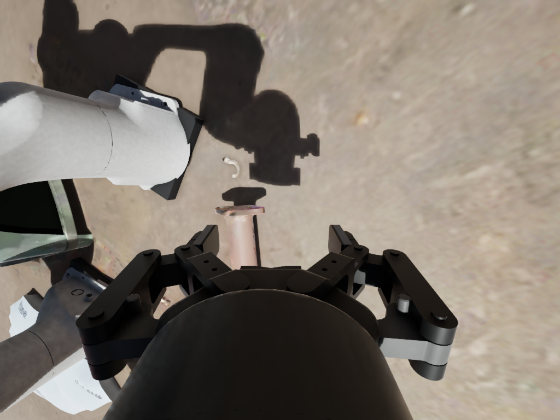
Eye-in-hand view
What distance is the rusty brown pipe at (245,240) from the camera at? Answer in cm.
39.0

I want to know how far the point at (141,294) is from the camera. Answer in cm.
11.2

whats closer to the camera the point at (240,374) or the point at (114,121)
point at (240,374)

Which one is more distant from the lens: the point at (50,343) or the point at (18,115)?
point at (50,343)

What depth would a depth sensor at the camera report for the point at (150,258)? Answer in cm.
13.0

